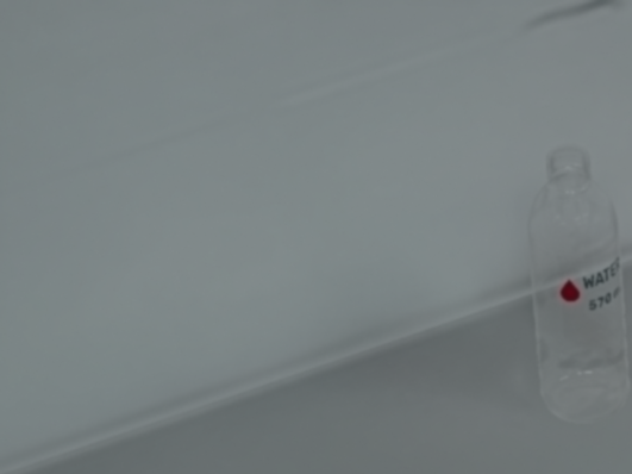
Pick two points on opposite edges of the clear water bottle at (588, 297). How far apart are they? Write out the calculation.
Real size ~ 6.4 cm
Endpoints: (533, 302), (623, 295)
Size in pixels = sqrt((623 - 533)**2 + (302 - 295)**2) = 90 px
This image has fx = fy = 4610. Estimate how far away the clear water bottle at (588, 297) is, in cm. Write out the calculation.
Depth = focal length * real size / size in pixels = 4610 * 6.4 / 90 = 327.8 cm
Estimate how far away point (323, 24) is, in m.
3.20
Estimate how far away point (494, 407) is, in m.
3.35
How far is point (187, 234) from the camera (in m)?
3.26
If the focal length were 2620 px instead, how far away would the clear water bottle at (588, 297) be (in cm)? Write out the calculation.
Depth = focal length * real size / size in pixels = 2620 * 6.4 / 90 = 186.3 cm
